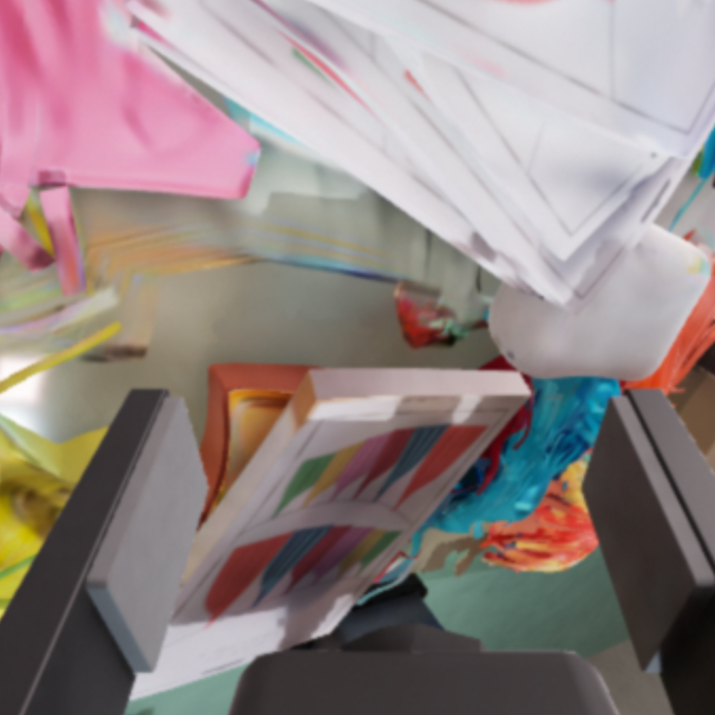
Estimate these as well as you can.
Query: I'm trying to figure out if the white flat packets at pixel (527,168) or pixel (496,362) is closer to the camera. Which?
Result: white flat packets at pixel (527,168)
Query: How far off is pixel (705,45) from whoever took this picture (inches)?
Result: 8.0
Query: Okay, pixel (56,127) versus pixel (618,233): which one's closer to the camera?
Result: pixel (56,127)
Query: What depth does the camera see pixel (307,26) at (inches)?
Result: 6.7
Query: What's the camera depth reading for pixel (39,591) (inches)?
Result: 3.1
Query: How far back from the lens is pixel (500,104) (inches)?
Result: 7.8
